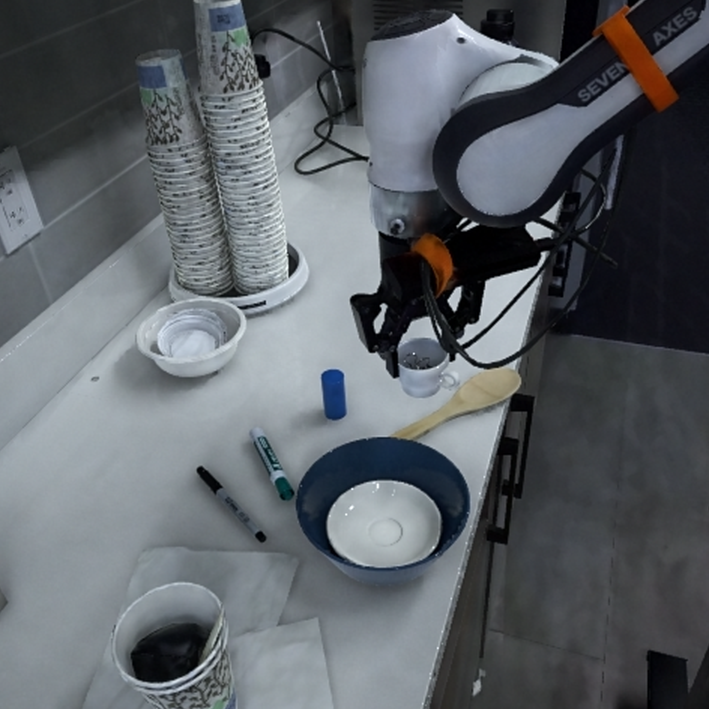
Quick one: depth of pixel 703,591 (feet)? approximately 5.5 ft
Let me know the depth of the paper cup at 209,687. Measure in feet. approximately 1.8 ft
how far apart the paper cup at 209,687 and the dark blue bowl at 391,466
Measure in feet. approximately 1.1 ft
